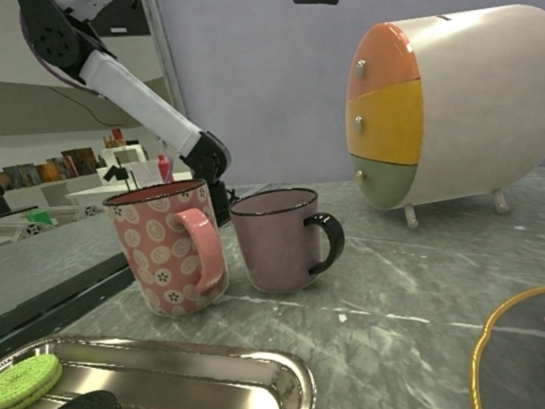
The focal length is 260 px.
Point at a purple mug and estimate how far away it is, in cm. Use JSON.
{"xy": [275, 222], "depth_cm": 21.6}
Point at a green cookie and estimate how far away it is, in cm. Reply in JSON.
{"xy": [19, 378], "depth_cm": 17.8}
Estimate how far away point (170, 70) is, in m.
0.733
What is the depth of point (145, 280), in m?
0.224
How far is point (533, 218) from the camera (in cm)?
32.3
